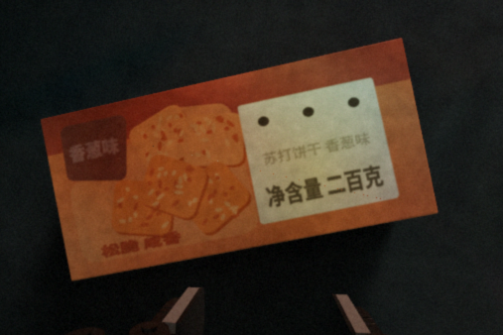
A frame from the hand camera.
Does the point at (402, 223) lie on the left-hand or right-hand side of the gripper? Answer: The answer is right.
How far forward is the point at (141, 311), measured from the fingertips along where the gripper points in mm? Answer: Roughly 74 mm ahead of the tips.
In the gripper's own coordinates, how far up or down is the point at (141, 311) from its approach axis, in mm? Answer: The gripper should go 34 mm down.
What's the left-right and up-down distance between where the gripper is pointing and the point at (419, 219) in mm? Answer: 101 mm right and 31 mm up.
